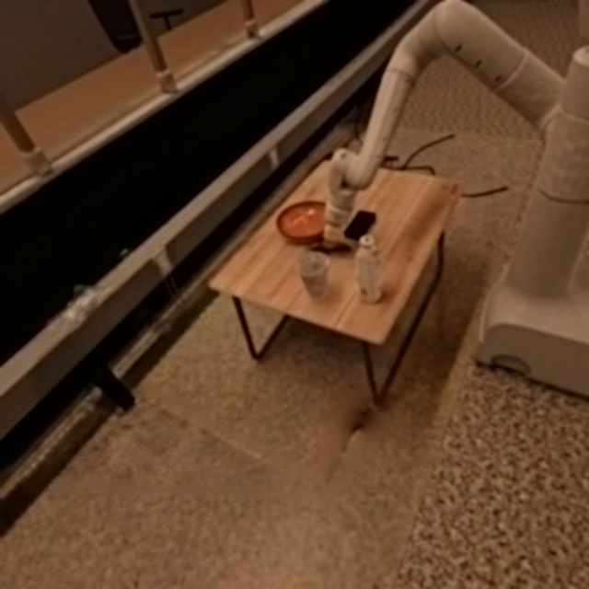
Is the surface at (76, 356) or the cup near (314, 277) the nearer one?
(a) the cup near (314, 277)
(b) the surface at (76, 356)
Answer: a
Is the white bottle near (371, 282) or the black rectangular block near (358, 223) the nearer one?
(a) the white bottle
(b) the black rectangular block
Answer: a
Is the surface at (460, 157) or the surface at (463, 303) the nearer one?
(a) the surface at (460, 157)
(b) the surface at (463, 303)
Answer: b
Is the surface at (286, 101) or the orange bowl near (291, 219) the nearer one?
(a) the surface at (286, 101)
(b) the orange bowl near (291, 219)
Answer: b
